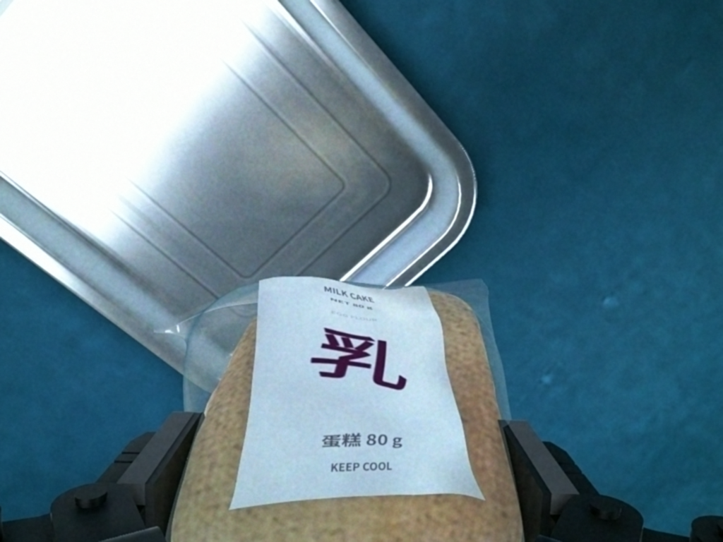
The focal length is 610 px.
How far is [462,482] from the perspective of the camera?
123 millimetres

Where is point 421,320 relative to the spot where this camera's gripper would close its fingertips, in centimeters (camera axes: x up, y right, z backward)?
(3.1, 1.8, -1.3)

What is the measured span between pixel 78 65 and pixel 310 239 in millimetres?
135

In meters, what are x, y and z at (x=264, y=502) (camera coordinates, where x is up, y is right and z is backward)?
(-0.044, -0.018, -0.117)

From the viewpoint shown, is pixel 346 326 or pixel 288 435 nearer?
pixel 288 435

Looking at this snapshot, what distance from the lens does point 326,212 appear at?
320mm

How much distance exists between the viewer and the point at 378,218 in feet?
1.06

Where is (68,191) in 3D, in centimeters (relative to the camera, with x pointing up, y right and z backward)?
(3.9, -14.4, -30.2)

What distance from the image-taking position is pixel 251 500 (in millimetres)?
117

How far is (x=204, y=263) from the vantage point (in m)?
0.32

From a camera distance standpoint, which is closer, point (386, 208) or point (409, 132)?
point (409, 132)

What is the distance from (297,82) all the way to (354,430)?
208 mm

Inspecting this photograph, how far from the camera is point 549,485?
0.367 feet

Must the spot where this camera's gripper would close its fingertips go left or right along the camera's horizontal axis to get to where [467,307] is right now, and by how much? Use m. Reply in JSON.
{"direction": "right", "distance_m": 0.034}

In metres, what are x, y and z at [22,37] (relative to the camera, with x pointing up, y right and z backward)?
(0.104, -0.151, -0.273)

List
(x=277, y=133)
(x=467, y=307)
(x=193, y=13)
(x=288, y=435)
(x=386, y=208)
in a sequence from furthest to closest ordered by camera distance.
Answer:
(x=386, y=208)
(x=277, y=133)
(x=193, y=13)
(x=467, y=307)
(x=288, y=435)

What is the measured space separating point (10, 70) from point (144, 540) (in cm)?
26.7

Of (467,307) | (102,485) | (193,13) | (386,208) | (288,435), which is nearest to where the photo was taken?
(102,485)

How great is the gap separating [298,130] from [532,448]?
214 mm

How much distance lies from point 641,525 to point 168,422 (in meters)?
0.10

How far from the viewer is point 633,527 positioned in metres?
0.10

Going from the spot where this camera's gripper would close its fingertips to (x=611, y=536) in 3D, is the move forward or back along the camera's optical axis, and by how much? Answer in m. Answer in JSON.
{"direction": "back", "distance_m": 0.053}

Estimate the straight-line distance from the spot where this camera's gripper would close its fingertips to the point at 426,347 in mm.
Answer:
32

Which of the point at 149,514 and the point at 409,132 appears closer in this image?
the point at 149,514

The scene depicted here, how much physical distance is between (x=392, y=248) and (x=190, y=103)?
0.12 meters

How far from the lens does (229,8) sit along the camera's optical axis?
276 mm

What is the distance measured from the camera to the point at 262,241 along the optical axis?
0.32m
